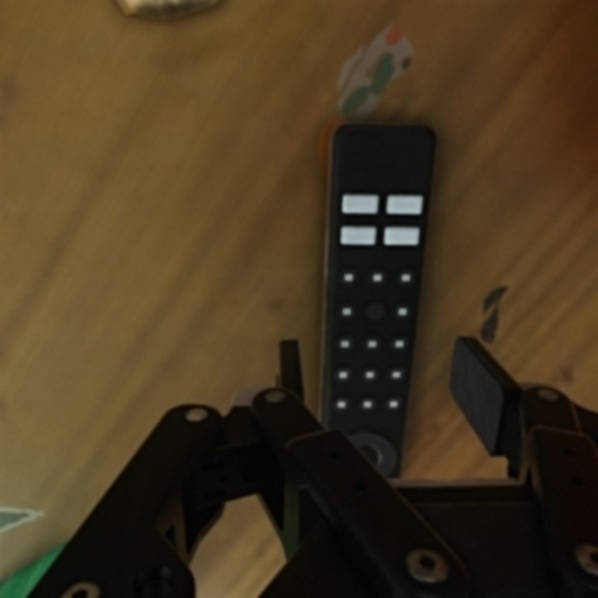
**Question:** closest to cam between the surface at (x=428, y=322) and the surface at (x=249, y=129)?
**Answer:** The surface at (x=249, y=129).

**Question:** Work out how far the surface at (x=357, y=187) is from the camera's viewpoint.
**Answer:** 15.6 cm.

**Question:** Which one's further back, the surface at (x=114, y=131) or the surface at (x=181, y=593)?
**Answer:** The surface at (x=114, y=131).

